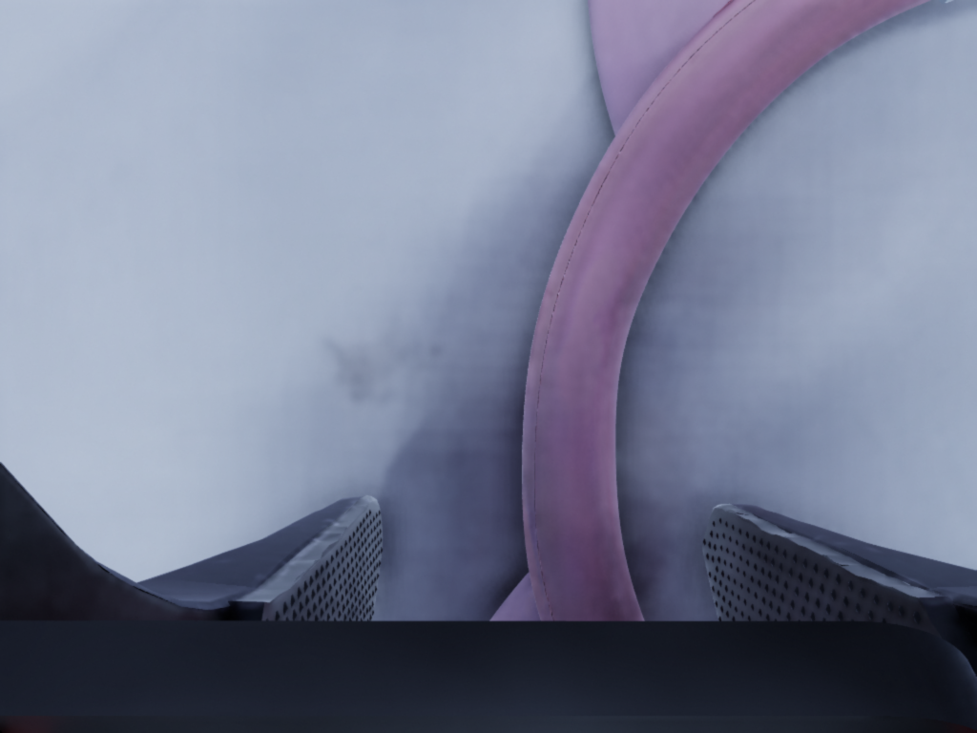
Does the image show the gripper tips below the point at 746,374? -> yes
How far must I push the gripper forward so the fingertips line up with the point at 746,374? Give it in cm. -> 2.7 centimetres
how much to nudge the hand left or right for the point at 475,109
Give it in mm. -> 11 millimetres left
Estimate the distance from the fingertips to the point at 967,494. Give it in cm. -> 8.0 centimetres
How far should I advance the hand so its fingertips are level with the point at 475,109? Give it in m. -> 0.058 metres
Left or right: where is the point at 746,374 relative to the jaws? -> right
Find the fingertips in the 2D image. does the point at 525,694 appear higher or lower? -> lower
